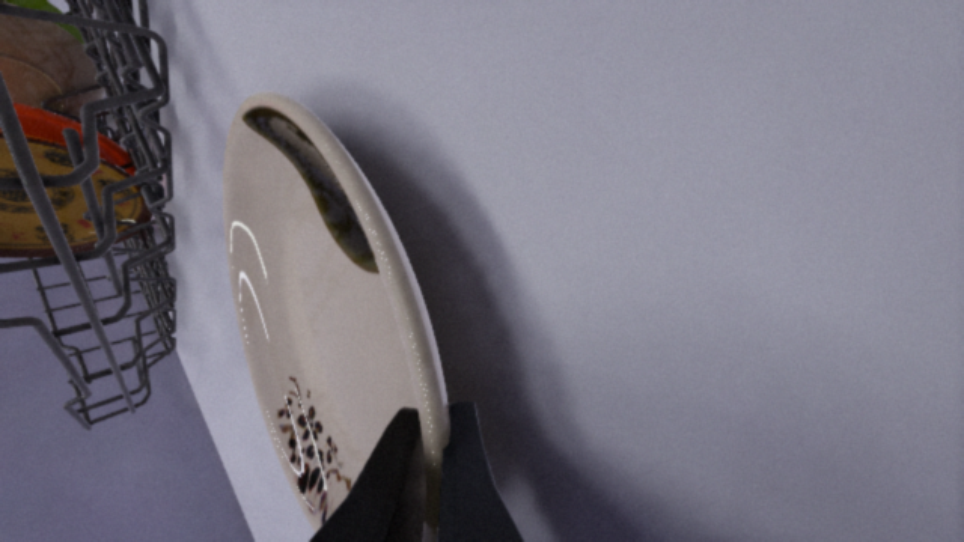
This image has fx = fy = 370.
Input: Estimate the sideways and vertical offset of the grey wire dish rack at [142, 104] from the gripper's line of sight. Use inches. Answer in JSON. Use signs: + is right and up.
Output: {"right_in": -7.3, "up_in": 3.7}
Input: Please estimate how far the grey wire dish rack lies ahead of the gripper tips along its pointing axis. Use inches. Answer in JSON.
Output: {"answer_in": 6.3}
